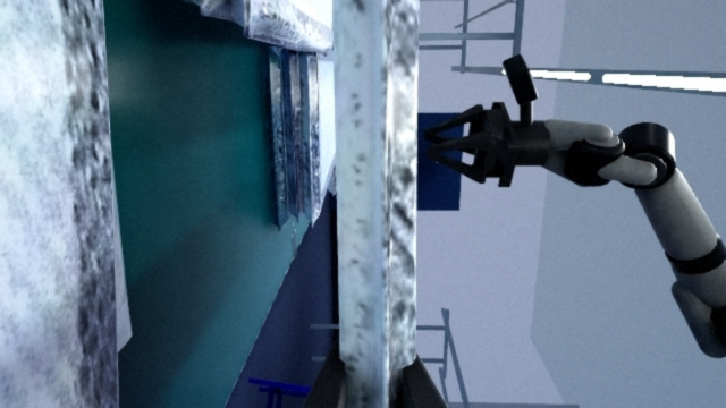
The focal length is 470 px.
What's farther from the viewpoint: pixel (75, 173) or pixel (345, 204)?
pixel (75, 173)

How far is pixel (75, 173) from pixel (554, 153)?
54.8 cm

what is distance of pixel (542, 152) to the camera
56.7 cm

Pixel (528, 88) to pixel (45, 253), how far?
49.7 cm

What's the z-distance of pixel (45, 253) from the camera?
12.5 cm

How far does the camera sit from pixel (57, 268)?
12.9 cm

the depth at pixel (528, 88)?
52.0 cm

distance camera pixel (554, 153)
57.9 cm

